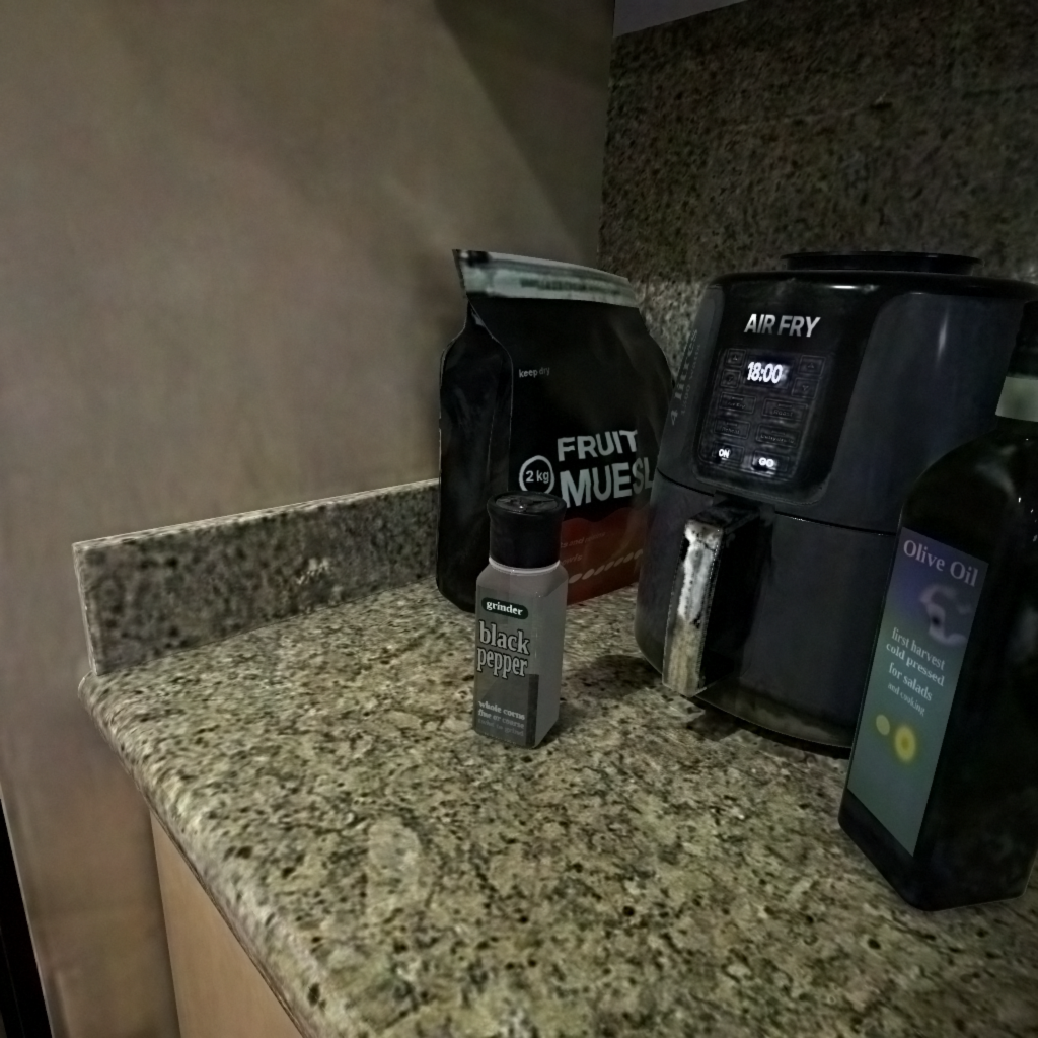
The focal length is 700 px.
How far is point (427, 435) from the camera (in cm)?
74.7
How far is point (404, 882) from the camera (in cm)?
37.2
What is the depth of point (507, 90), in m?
0.713
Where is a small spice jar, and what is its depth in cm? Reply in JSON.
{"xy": [528, 533], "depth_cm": 44.4}
